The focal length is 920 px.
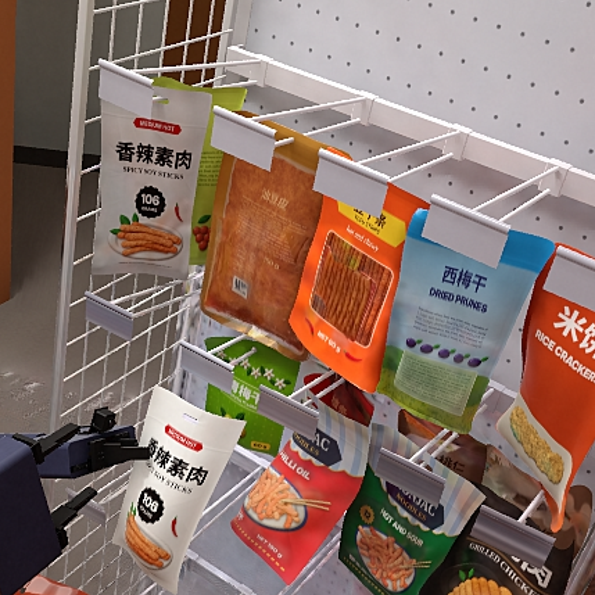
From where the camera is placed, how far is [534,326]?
967mm

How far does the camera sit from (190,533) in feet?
3.713

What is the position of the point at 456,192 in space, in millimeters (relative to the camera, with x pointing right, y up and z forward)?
(204, 135, 1202)

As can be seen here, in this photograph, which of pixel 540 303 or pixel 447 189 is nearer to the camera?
pixel 540 303

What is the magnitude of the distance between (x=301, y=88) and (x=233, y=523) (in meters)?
0.582

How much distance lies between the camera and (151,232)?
46.10 inches

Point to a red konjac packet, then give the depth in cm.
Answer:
[294,499], 115.3 cm

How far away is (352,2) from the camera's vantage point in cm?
118.9

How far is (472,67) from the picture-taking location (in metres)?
1.136

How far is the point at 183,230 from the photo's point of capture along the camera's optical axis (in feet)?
3.879

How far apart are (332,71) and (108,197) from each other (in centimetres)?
34.3

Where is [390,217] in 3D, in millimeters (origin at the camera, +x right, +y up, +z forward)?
(97, 84, 982)

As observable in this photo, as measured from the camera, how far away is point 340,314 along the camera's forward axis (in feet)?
3.477

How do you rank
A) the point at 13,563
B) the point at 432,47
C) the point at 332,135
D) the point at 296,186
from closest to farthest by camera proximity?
1. the point at 13,563
2. the point at 296,186
3. the point at 432,47
4. the point at 332,135

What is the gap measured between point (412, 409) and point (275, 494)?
9.41 inches

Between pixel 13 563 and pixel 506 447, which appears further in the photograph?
pixel 506 447

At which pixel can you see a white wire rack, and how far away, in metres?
[436, 63], 1.158 metres

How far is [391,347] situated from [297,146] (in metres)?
0.254

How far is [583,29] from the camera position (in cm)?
105.5
